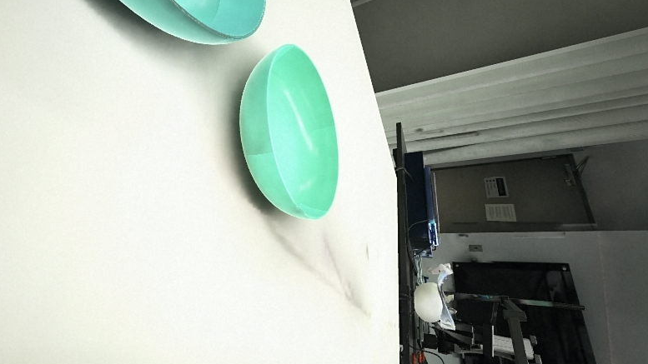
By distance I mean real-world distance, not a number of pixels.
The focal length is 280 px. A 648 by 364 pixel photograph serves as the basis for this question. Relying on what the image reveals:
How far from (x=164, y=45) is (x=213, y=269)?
0.461ft

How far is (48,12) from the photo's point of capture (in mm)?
103

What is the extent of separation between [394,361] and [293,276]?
26.44 inches

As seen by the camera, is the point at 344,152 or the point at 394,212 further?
the point at 394,212

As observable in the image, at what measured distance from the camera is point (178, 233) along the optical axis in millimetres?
150

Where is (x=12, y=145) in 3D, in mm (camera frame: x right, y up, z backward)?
(-112, 13, -87)

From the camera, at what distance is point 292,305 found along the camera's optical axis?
267 mm

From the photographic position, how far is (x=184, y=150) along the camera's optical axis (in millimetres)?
161

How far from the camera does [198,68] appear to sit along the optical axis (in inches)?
7.11

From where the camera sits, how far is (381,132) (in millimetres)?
929

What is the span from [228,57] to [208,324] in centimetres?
19.3

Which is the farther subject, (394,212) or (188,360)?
(394,212)

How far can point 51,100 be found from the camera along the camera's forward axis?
0.100 metres

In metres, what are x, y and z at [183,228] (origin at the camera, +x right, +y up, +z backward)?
(-0.084, -0.028, -0.154)

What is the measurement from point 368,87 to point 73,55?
0.729m

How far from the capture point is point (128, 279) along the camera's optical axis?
12.0cm

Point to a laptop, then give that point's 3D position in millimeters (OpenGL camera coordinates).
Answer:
(430, 216), at (491, -171, -1386)

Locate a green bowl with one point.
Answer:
(295, 136)

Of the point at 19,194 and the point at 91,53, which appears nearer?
the point at 19,194
